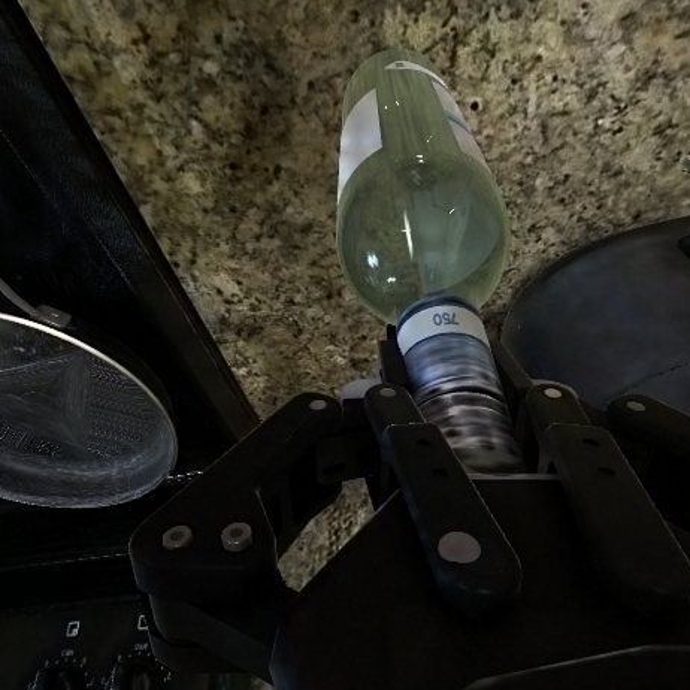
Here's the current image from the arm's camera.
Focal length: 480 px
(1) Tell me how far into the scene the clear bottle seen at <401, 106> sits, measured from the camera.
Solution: 23.1 cm
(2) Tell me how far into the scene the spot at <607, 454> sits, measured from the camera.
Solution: 9.0 cm
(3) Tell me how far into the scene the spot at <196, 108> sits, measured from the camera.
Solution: 35.0 cm
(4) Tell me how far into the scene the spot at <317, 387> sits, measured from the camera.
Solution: 54.8 cm
